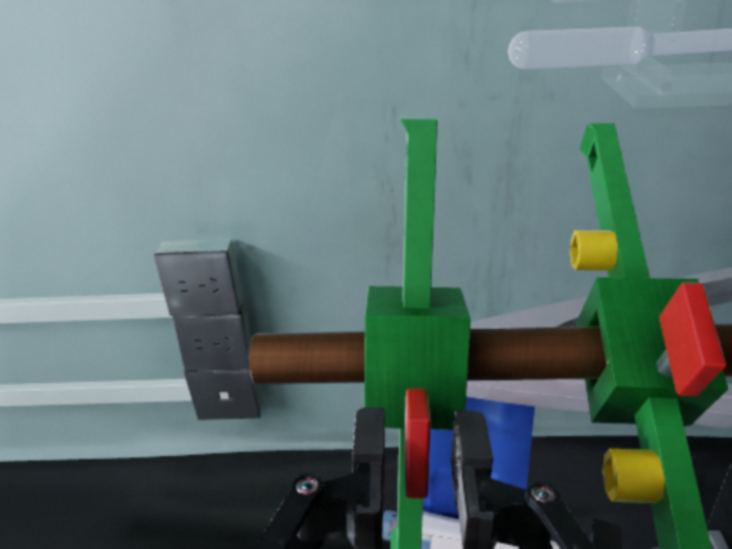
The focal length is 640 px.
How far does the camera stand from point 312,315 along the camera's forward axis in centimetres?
82.1

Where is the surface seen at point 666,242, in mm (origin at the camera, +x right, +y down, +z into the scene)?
(359, -38, 759)

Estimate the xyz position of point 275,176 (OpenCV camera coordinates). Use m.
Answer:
(-0.103, -0.111, 0.720)

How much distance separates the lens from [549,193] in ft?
2.387

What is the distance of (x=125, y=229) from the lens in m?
0.758

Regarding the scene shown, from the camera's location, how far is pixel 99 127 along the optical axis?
692 mm

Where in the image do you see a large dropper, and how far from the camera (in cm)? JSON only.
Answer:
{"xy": [525, 52], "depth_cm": 24.3}

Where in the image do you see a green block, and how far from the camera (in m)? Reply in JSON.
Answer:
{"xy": [645, 373], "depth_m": 0.176}

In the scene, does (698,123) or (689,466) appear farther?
(698,123)

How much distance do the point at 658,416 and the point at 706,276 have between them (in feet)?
0.903

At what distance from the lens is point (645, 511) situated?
835 millimetres

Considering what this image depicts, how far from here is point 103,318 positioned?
809 mm

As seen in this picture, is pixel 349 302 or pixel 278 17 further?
pixel 349 302

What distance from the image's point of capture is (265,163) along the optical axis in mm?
712

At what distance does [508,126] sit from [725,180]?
0.259 meters

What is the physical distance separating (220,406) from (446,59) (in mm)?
531

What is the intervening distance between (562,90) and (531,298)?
0.261 metres

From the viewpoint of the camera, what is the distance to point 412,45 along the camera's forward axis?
0.643 metres

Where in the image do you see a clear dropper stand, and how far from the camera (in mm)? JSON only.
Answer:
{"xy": [629, 80], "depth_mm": 255}

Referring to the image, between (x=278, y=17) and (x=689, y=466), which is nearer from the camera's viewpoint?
(x=689, y=466)
